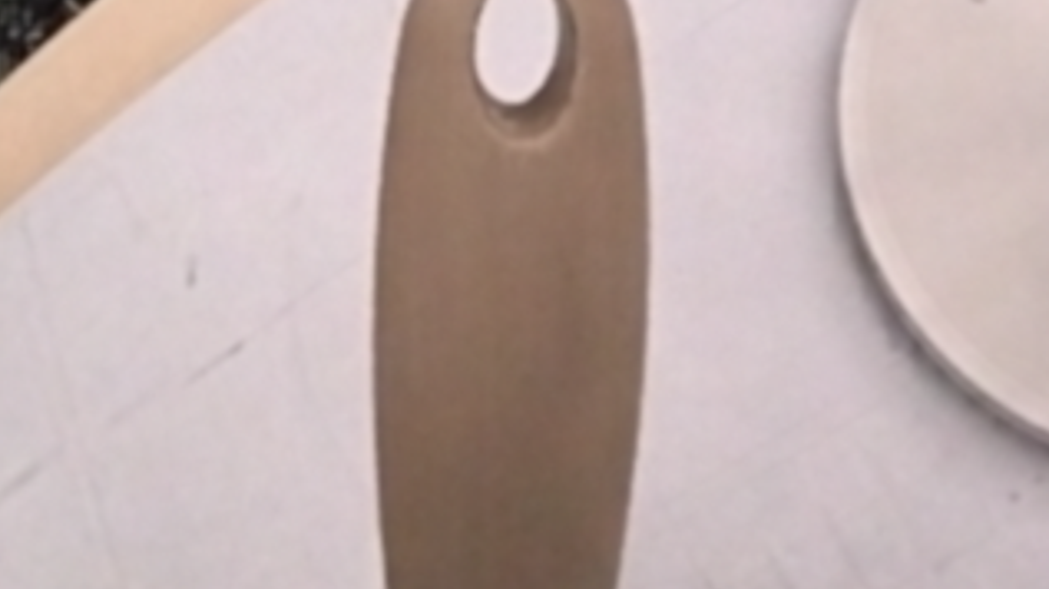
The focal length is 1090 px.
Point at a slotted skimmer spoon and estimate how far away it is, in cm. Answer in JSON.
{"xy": [511, 342], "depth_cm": 8.9}
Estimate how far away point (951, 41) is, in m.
0.300
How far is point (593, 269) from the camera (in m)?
0.089
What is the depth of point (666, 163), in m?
0.343
